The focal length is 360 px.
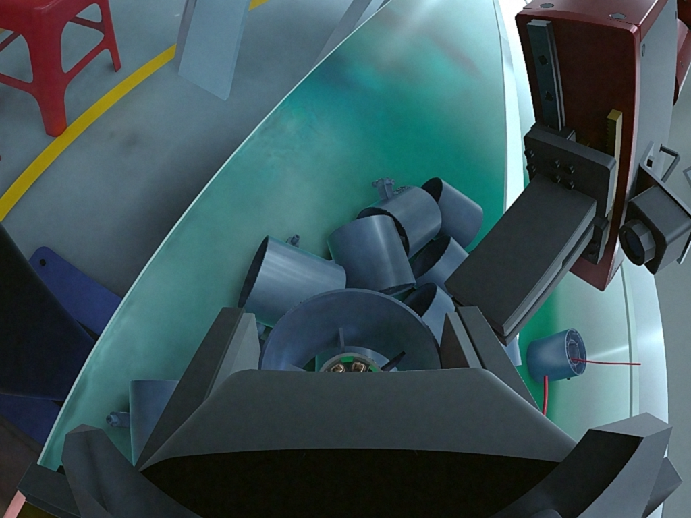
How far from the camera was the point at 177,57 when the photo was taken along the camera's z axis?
108.6 centimetres

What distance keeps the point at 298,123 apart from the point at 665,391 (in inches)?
39.91

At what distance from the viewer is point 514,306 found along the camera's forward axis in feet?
0.355

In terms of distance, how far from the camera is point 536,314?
399mm

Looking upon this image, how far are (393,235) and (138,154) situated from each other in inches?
39.22

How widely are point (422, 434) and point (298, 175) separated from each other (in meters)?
0.300

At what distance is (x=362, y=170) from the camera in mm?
342

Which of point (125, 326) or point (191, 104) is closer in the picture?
point (125, 326)

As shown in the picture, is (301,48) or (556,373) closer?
(556,373)

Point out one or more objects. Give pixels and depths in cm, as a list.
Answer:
- red stool [29,19]: 49.6 cm
- white rail [511,179]: 48.7 cm
- fan housing [553,353]: 32.7 cm

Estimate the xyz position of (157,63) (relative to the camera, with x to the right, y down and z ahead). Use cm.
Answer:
(-70.8, -73.8, 108.6)

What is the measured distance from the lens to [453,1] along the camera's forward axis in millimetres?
853

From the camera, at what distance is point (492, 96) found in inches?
24.11

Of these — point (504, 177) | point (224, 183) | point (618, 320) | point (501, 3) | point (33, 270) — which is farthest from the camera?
point (501, 3)

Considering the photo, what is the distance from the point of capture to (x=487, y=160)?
18.99 inches

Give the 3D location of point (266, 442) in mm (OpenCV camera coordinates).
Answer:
(-4, 9, 16)

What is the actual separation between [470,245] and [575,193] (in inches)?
10.54

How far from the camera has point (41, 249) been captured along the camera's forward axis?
0.686 metres
